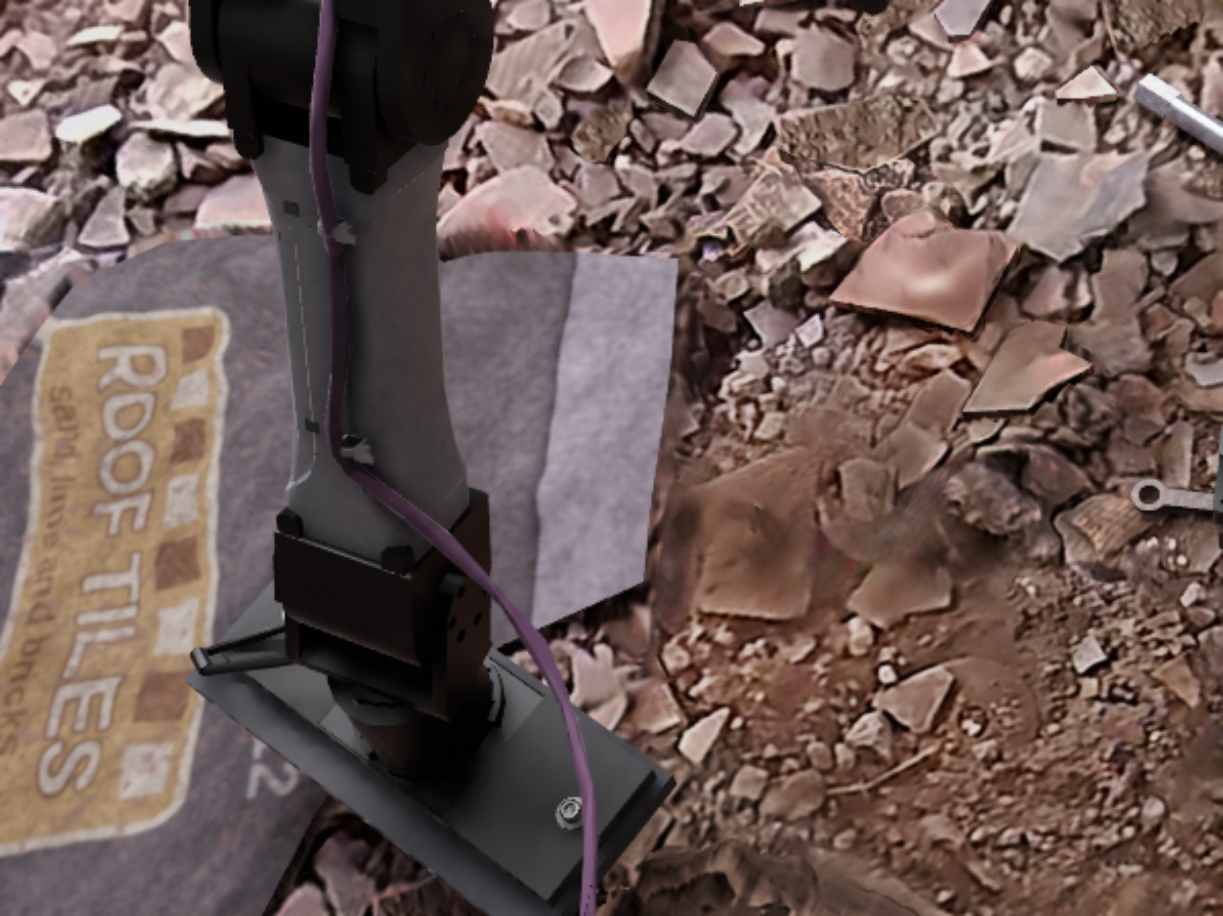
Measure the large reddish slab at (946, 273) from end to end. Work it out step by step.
Physical span ≈ 7.9 cm
Opposite edges: (864, 255), (1001, 286)
Span in the image = √((1001 − 864)² + (286 − 255)²) = 140 px
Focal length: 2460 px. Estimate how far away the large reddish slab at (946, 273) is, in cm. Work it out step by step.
Depth = focal length × physical span ÷ span in the image = 2460 × 7.9 ÷ 140 = 138.8 cm
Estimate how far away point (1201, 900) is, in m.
1.165
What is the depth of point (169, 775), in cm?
123.0
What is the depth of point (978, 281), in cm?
131.5
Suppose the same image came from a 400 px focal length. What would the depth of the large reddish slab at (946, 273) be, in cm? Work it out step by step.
Depth = focal length × physical span ÷ span in the image = 400 × 7.9 ÷ 140 = 22.6 cm
